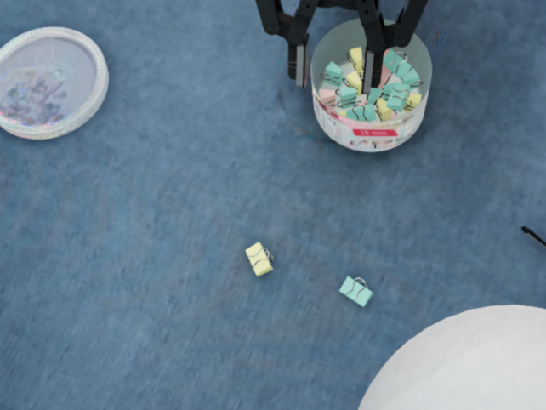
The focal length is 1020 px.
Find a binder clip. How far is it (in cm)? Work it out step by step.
Location: (388, 62)
Opposite edges: (387, 53), (408, 71)
Size in the image = √((408 - 387)² + (71 - 53)²) = 28 px
True size ≈ 2.2 cm
Depth = focal length × true size / size in the image = 1020 × 2.2 / 28 = 80.1 cm
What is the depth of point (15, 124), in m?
0.802
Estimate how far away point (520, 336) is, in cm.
33.5
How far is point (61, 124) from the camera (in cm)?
80.2
